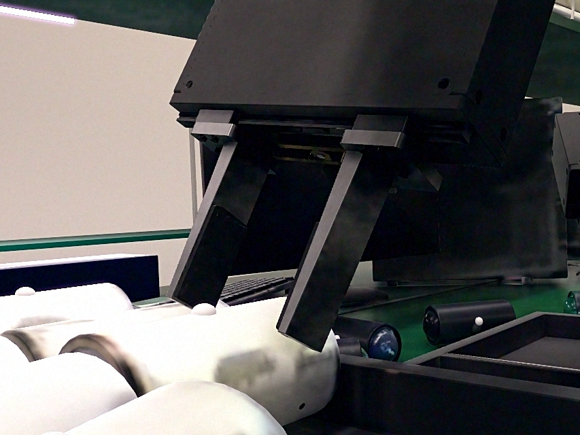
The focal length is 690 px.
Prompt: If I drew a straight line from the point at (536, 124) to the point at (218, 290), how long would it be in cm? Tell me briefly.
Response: Approximately 121.8 centimetres.

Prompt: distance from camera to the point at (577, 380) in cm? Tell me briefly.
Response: About 54.0 centimetres.

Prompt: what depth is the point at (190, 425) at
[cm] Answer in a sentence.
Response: The camera is 13.5 centimetres from the point at (190, 425).

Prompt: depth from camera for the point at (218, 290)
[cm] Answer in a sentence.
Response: The depth is 30.5 centimetres.

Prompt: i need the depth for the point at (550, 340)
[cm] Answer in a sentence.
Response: It's about 78.9 centimetres away.

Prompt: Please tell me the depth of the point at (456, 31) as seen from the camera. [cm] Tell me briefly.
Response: 25.0 centimetres, roughly.

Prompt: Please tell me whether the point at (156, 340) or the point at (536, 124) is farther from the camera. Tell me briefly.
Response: The point at (536, 124), I'd say.

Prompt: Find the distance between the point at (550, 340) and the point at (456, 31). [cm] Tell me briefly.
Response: approx 62.5 centimetres

